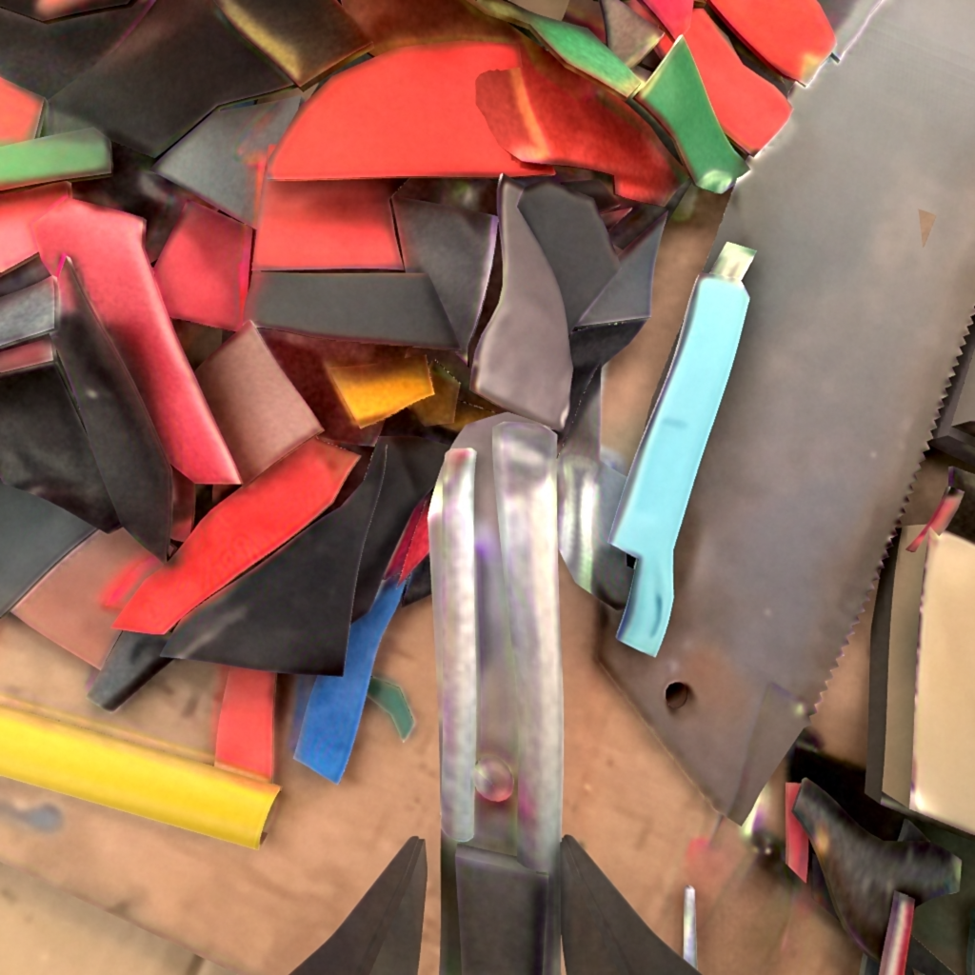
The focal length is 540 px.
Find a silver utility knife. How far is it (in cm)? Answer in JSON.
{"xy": [504, 567], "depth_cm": 10.5}
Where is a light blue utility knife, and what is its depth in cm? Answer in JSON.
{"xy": [720, 327], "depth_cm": 17.6}
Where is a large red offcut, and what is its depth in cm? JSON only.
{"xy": [400, 114], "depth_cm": 15.1}
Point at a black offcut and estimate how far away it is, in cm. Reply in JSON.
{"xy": [268, 612], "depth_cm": 16.3}
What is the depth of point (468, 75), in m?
0.16
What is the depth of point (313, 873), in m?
0.17
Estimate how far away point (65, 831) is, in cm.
17.1
